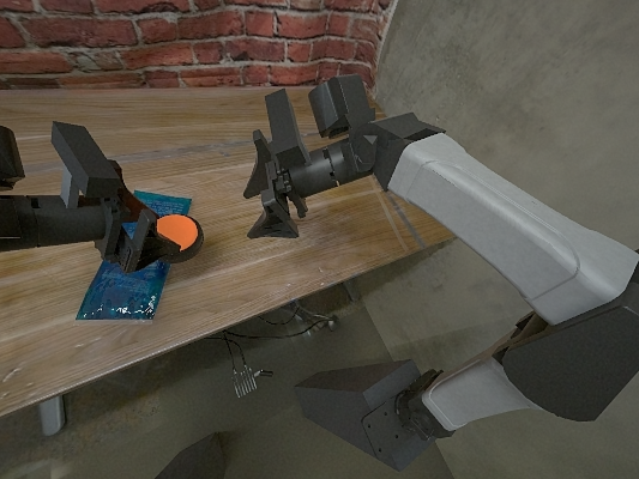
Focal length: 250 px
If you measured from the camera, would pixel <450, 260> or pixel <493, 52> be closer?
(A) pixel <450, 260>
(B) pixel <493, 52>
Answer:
B
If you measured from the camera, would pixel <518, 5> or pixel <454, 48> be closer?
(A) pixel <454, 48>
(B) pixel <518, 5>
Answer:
B
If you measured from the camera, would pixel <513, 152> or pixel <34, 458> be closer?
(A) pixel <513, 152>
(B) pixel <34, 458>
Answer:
A
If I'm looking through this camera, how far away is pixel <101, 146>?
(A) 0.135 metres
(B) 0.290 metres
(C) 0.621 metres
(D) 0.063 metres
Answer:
C
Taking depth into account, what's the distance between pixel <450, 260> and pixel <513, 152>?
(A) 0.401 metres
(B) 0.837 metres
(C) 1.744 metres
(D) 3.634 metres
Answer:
A
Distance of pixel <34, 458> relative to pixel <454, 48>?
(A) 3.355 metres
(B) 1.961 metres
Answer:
B
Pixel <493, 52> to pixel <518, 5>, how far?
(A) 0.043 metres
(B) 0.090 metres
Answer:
B
